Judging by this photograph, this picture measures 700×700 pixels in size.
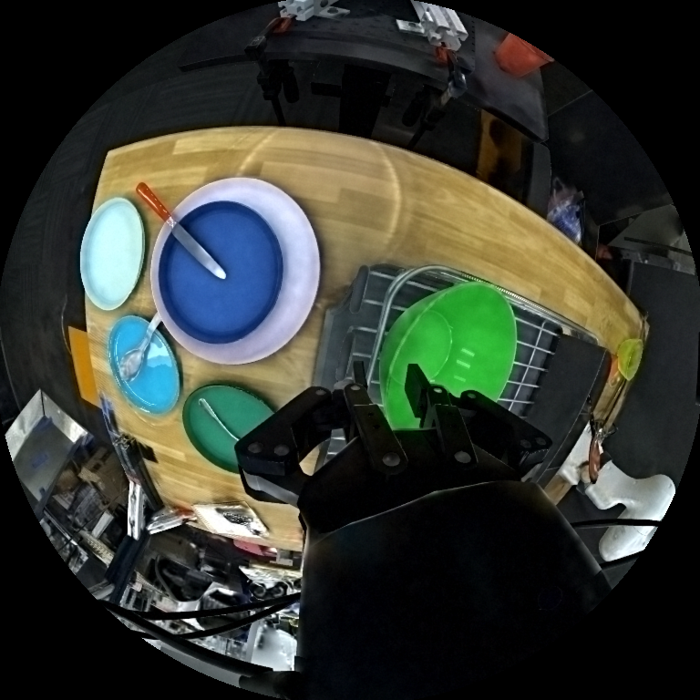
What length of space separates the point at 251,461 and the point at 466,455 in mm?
74

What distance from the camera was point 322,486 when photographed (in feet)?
0.220

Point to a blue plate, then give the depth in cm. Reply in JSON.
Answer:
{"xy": [252, 257], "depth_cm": 27.6}

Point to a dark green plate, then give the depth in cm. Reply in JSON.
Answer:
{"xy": [252, 410], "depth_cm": 34.6}

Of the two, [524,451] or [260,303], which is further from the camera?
[260,303]

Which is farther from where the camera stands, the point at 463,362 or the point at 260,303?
the point at 260,303

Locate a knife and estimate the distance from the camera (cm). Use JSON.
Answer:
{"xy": [201, 252], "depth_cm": 25.8}

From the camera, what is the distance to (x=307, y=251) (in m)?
0.272

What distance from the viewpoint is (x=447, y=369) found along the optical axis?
10.56 inches

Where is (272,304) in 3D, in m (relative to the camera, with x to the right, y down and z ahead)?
(-0.095, -0.055, 0.285)

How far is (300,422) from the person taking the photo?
0.098m

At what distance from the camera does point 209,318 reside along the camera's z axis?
297mm

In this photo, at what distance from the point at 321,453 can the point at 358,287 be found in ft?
0.548

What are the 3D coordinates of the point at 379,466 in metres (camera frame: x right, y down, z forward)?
(0.009, 0.035, 0.069)

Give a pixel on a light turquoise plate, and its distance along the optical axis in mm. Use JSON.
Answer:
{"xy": [105, 262], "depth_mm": 245}

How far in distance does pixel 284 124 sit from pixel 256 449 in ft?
1.786

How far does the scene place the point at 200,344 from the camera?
0.978 ft

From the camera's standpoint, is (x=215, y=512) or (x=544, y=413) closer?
(x=544, y=413)

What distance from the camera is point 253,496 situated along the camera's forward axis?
80mm

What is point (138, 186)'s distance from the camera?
0.188m

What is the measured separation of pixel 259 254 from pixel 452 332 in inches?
9.79
